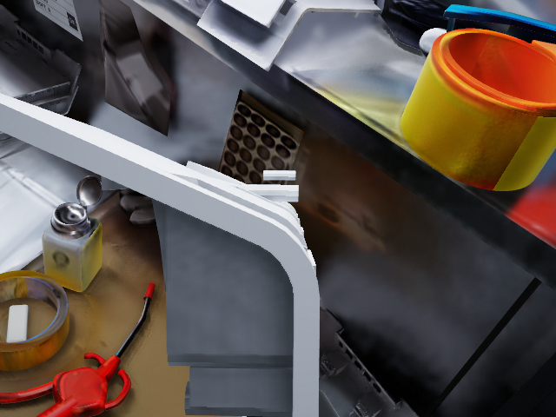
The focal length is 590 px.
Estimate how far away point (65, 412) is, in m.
0.573
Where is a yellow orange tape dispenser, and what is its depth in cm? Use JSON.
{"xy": [510, 104], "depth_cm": 29.8}
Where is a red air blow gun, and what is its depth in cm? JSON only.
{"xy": [70, 387], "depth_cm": 59.3}
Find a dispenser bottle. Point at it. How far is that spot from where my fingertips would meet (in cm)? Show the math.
Where the fingertips would meet: at (292, 416), depth ≈ 10.5 cm
Dispenser bottle: at (67, 265), depth ≈ 66.6 cm
Forward = object depth - fingertip depth = 66.6 - 10.5 = 56.1 cm
Right of the fingertips ≈ -24.2 cm
Down from the fingertips ≈ 2.7 cm
Total distance = √(forward² + right² + down²) = √(56.1² + (-24.2)² + 2.7²) = 61.2 cm
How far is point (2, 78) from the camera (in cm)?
76.6
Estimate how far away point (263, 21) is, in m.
0.356
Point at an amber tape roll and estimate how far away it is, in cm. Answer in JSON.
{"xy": [60, 325], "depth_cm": 62.5}
